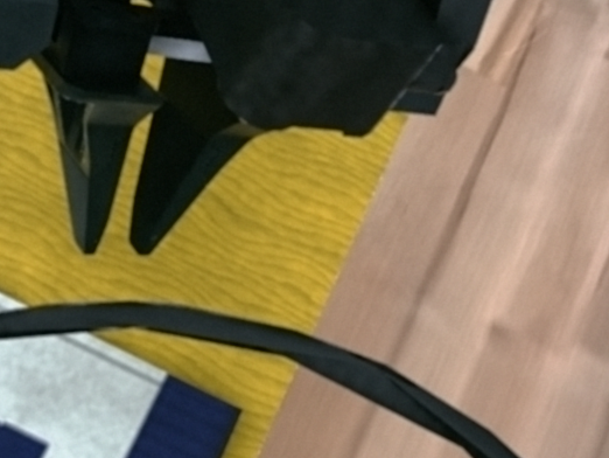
Depth of the point at x=512, y=270 from the viewer? (in inches) Number only.
21.7
I'd like to know which is nearer the camera: the point at x=183, y=319 or the point at x=355, y=397.
point at x=183, y=319
Judging by depth only, is the point at x=554, y=20 nearer to the viewer than the point at x=244, y=23? Write 1 for yes and 0 for no.
0
Find the depth of the point at x=459, y=115. (in inches) Number only.
22.8
Compute the depth of the point at x=134, y=29 in camera coordinates. (in inches) Number only.
10.2
Let me check the distance from the point at x=183, y=319 to the point at x=554, y=20. (in inches) Number only.
20.3
